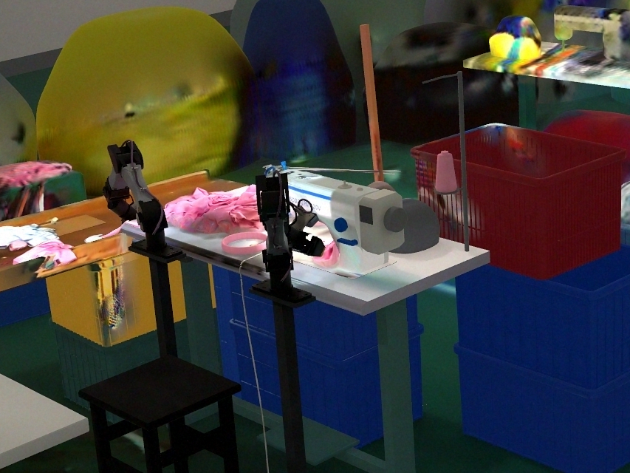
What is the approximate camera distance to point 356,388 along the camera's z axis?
4.86 metres

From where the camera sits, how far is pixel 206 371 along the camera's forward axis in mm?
4528

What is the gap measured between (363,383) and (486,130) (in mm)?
968

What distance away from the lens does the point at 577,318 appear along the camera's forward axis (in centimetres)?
445.4

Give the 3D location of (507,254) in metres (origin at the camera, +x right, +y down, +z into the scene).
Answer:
(0.609, 0.057, 4.585)

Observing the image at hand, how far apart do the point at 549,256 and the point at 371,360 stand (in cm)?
75.3

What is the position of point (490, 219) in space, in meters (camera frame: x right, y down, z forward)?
(0.557, -0.055, 4.599)

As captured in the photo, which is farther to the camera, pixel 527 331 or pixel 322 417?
pixel 322 417

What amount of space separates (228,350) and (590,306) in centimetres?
147.4

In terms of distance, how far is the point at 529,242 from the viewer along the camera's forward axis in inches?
177.00

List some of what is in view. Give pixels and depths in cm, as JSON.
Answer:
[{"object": "plastic crate", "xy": [601, 324], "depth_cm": 445.1}, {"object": "thread cone", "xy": [443, 169], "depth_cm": 438.1}, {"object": "dark stool", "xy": [176, 391], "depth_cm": 440.3}]

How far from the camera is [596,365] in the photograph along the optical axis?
176.36 inches

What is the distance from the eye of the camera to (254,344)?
5.12 metres

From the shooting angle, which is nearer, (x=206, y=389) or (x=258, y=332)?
(x=206, y=389)

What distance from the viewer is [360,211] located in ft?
14.16

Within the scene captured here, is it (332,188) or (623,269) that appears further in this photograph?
(623,269)

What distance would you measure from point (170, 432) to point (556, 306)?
4.278 ft

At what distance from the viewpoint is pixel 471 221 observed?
4.67m
